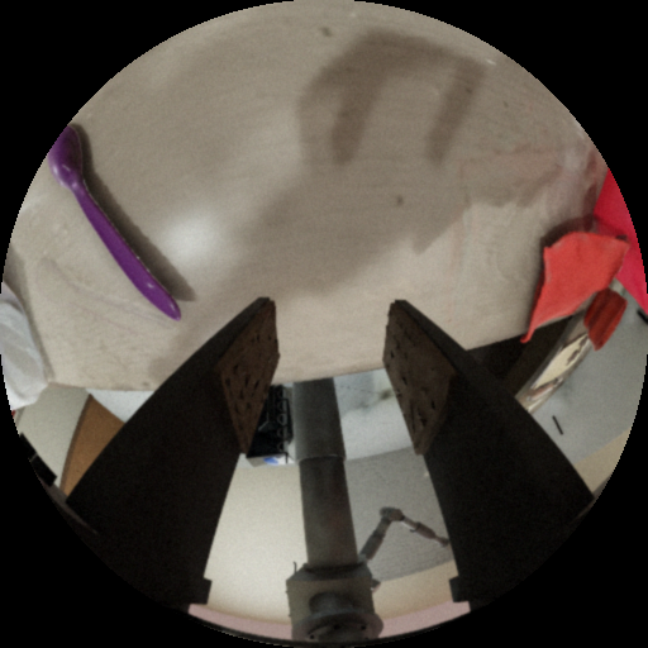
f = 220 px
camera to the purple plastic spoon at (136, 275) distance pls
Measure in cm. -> 9.8
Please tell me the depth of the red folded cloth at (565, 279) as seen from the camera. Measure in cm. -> 12.0
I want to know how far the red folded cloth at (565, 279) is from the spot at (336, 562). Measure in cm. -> 67.8
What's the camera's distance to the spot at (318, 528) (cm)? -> 39.7
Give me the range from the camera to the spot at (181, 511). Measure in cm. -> 1.9
